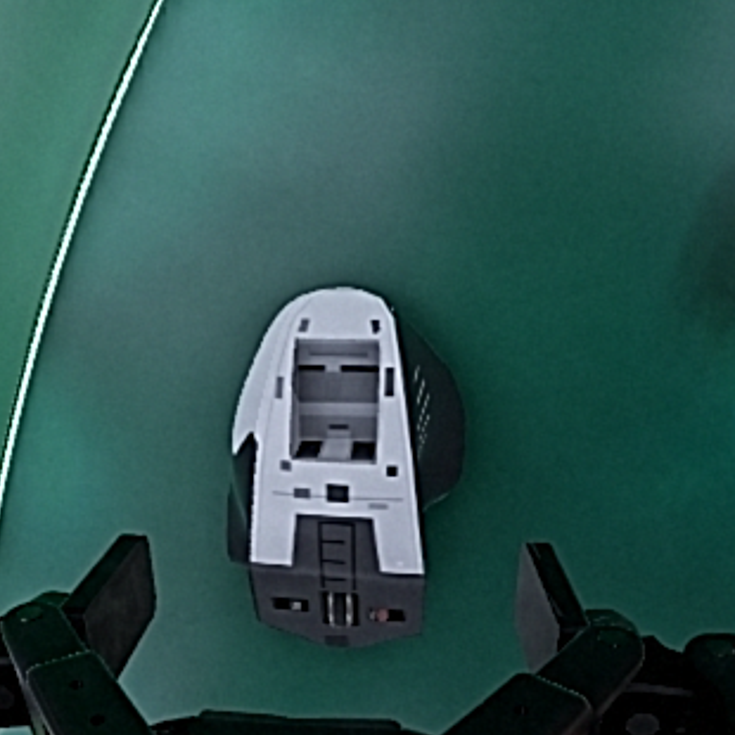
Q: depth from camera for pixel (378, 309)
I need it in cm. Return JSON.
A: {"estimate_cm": 19.0}
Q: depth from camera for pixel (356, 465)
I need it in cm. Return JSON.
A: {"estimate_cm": 17.4}
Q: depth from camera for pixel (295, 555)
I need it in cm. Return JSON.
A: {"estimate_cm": 18.3}
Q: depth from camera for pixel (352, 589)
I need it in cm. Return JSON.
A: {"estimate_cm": 18.9}
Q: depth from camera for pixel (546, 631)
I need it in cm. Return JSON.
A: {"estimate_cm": 11.8}
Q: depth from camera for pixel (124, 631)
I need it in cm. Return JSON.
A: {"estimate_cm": 13.0}
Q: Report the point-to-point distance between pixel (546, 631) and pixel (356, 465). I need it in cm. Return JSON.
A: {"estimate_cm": 7.2}
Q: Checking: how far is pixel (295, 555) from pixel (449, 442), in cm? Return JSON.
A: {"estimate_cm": 6.0}
